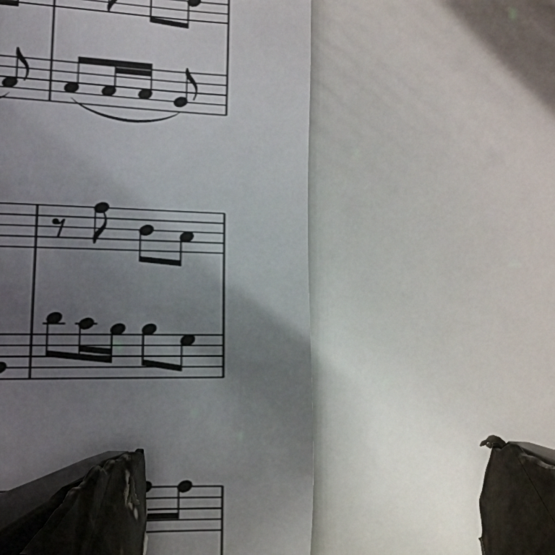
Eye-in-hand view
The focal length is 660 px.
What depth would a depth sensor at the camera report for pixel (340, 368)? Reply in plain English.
Somewhere near 0.116 m.
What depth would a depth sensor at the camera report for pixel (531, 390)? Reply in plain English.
Somewhere near 0.121 m.
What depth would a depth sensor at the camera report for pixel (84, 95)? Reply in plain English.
Somewhere near 0.107 m.
